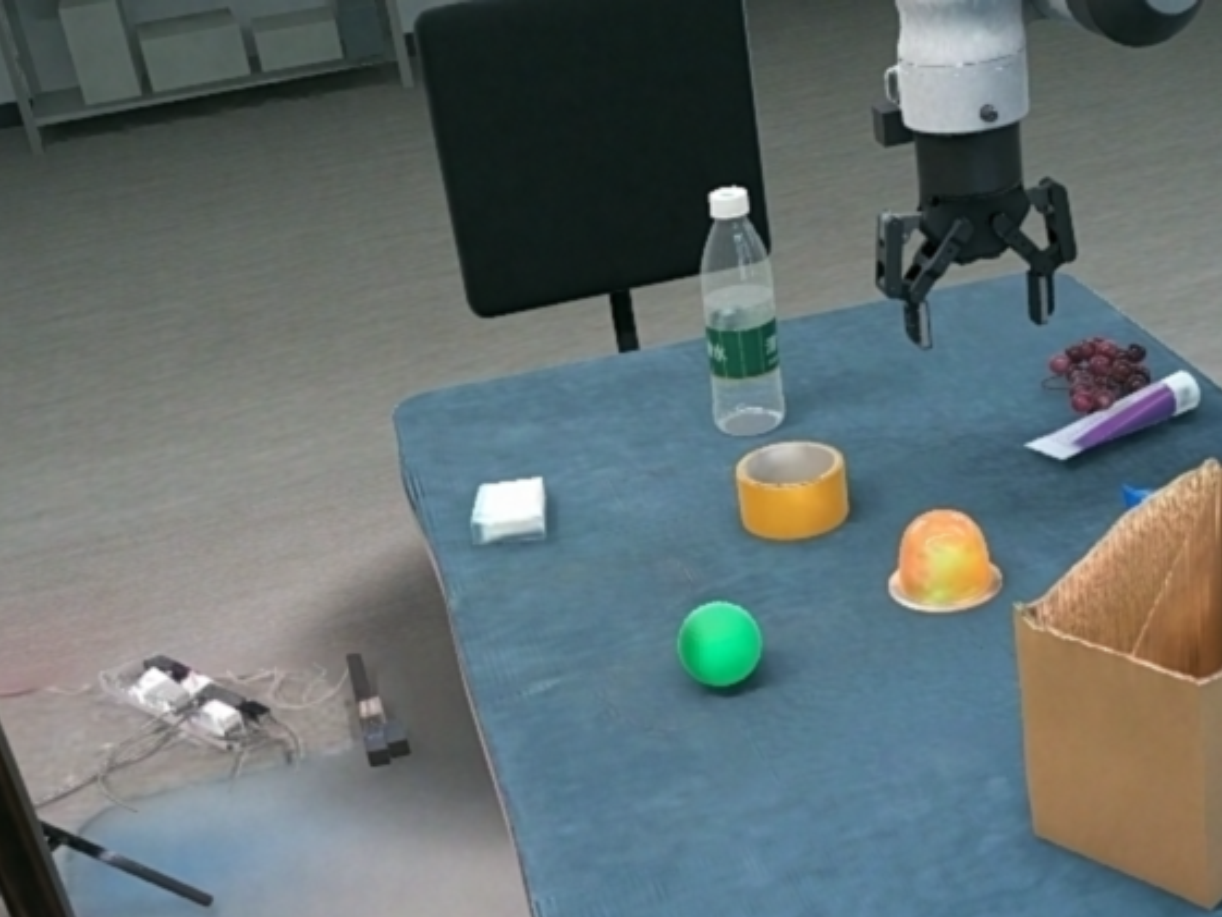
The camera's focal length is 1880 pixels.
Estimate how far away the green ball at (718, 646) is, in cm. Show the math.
Real span ≈ 5.8 cm
Edges: (718, 603), (718, 686)
Span in the image = 686 - 603 = 83 px
Distance from the camera = focal length × real span / span in the image = 1880 × 5.8 / 83 = 131.4 cm
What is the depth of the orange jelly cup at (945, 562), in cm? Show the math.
Real span ≈ 7.7 cm
Edges: (945, 509), (945, 612)
Span in the image = 612 - 509 = 103 px
Distance from the camera = focal length × real span / span in the image = 1880 × 7.7 / 103 = 140.5 cm
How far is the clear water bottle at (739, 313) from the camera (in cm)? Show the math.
Real span ≈ 19.8 cm
Edges: (730, 218), (751, 435)
Span in the image = √((751 - 730)² + (435 - 218)²) = 218 px
Distance from the camera = focal length × real span / span in the image = 1880 × 19.8 / 218 = 170.8 cm
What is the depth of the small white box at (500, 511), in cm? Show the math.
Real span ≈ 6.0 cm
Edges: (473, 514), (544, 508)
Span in the image = √((544 - 473)² + (514 - 508)²) = 71 px
Distance from the camera = focal length × real span / span in the image = 1880 × 6.0 / 71 = 158.9 cm
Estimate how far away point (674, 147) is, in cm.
253.6
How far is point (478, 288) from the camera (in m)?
2.548
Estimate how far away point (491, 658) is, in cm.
141.0
